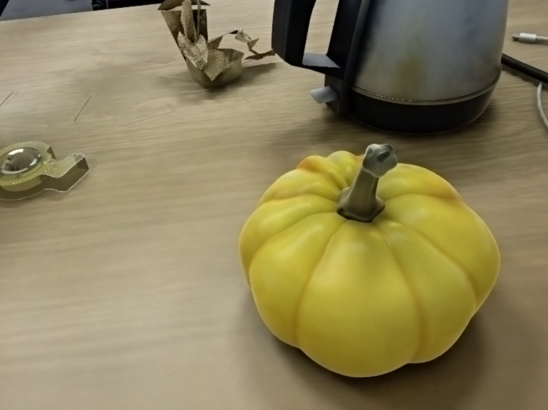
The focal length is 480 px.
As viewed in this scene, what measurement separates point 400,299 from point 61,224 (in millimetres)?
241

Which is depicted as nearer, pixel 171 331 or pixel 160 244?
pixel 171 331

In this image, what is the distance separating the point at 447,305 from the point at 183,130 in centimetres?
27.8

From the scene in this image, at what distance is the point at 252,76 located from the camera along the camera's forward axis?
48.6cm

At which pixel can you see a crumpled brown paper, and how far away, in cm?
(191, 21), 46.6 cm

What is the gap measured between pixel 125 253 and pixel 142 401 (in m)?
0.104

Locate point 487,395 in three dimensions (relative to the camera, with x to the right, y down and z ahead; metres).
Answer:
(0.102, 0.092, 0.239)

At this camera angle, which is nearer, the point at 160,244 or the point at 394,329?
the point at 394,329

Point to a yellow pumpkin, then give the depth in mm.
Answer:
(349, 234), 229 mm

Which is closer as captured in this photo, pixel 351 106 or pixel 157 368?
pixel 157 368

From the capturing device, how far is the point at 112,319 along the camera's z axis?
10.82 inches

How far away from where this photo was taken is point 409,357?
226 mm

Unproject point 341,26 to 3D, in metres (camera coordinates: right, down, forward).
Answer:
(0.053, -0.141, 0.382)

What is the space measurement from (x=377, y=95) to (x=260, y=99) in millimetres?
116

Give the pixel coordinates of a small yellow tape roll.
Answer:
[33, 159]

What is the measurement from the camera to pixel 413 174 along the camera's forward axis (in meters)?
0.261

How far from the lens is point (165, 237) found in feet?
1.058

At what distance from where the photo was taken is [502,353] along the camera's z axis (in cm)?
25.5

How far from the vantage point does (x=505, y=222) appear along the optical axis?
324 millimetres

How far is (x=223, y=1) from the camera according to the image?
646 millimetres
